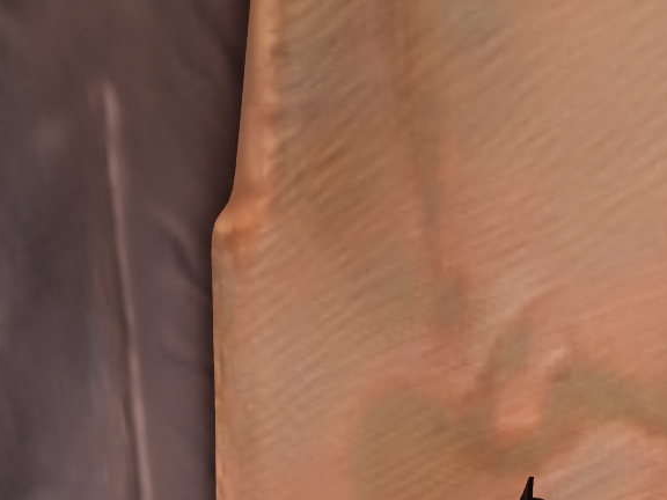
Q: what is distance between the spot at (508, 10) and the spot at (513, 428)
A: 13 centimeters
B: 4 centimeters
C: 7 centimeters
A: C
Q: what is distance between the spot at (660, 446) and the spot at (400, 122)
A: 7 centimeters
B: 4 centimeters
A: A
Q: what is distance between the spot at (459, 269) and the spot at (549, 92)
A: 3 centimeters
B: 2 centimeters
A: A
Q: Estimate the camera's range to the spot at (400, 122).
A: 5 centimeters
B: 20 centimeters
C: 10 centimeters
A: C
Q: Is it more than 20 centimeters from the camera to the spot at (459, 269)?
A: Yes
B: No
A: B
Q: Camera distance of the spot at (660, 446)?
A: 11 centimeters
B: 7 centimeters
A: A
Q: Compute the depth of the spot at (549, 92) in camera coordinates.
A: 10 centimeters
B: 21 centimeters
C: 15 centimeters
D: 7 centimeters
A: A
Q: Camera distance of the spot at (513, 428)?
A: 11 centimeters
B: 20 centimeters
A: A
